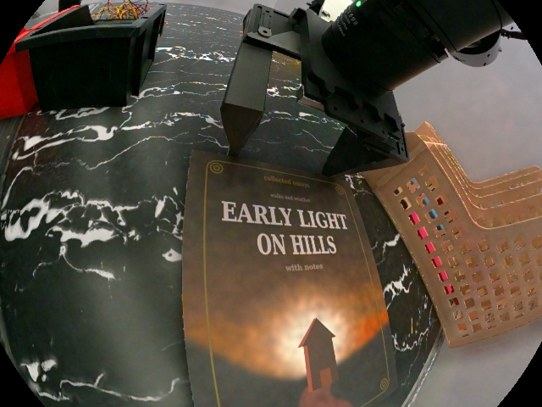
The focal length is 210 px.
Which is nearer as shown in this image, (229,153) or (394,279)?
(229,153)

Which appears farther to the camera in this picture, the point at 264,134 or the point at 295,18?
the point at 264,134

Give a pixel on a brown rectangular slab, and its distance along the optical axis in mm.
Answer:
[249,244], 125 mm

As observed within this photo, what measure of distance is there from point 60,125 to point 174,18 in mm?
456

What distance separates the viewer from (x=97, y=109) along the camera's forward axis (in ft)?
0.43

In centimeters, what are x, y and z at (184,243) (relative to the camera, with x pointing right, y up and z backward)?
(-4.8, -2.2, -10.8)

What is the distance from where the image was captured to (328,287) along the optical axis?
13.2cm

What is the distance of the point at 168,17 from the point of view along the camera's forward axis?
32.7 centimetres

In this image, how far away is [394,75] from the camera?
83mm

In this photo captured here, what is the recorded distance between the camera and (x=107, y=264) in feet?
0.29

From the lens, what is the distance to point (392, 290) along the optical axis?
172 mm

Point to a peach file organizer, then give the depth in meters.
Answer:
[433,163], 0.173 meters

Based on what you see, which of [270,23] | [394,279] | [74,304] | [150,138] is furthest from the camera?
[394,279]

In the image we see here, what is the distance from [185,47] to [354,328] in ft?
1.37

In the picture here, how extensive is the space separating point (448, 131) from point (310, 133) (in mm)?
434

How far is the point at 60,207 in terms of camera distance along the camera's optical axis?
87mm

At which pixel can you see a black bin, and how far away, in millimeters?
[81, 63], 90 millimeters

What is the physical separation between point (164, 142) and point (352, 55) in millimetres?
145

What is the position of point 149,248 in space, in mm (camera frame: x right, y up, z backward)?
(-71, -26, -106)

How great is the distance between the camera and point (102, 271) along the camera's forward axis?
0.283 feet
